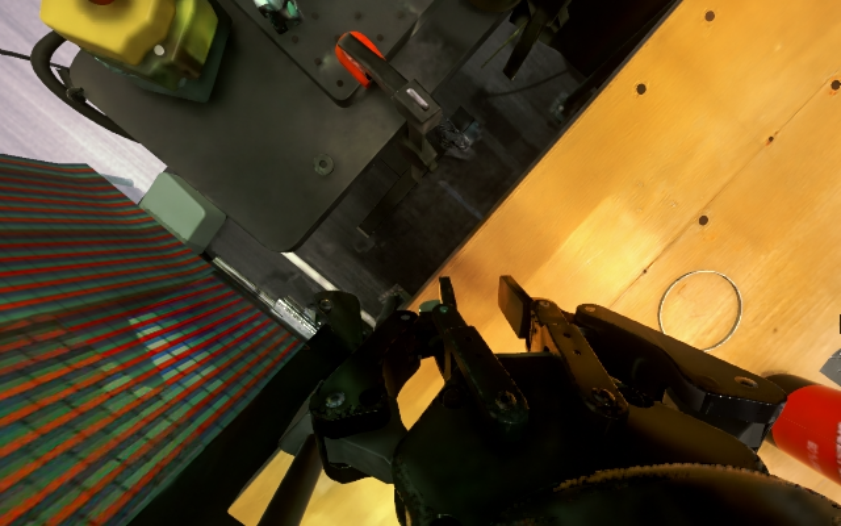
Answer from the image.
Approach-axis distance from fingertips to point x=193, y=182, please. about 10.5 centimeters
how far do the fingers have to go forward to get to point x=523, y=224 about 8.1 centimeters
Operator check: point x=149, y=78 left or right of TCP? left
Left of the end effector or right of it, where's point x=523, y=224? right
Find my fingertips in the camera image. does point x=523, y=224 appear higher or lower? higher
